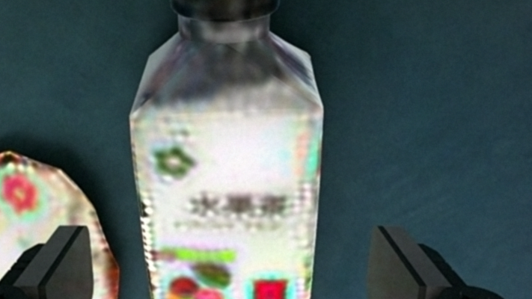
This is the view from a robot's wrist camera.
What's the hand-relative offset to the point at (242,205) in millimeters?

4 mm to the right / 5 mm up / 27 mm forward.

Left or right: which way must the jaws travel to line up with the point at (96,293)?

Left.

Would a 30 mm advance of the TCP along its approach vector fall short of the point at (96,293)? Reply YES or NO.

YES.

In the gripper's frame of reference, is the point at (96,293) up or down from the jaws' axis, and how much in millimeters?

49 mm down.

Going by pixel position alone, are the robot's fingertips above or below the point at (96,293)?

Above.

